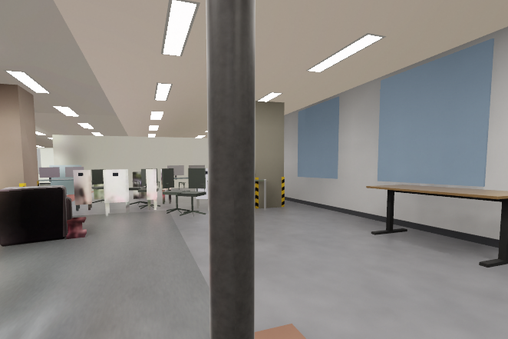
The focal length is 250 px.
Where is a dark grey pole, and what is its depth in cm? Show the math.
Location: (229, 323)
Edges: (208, 186), (254, 186)
Size in the image = 254 - 208 = 46 px
True size ~ 1.7 cm
Depth = focal length * true size / size in the image = 250 * 1.7 / 46 = 9.2 cm
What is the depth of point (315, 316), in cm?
174.1
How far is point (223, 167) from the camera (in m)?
0.09
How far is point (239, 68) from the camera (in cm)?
8.6
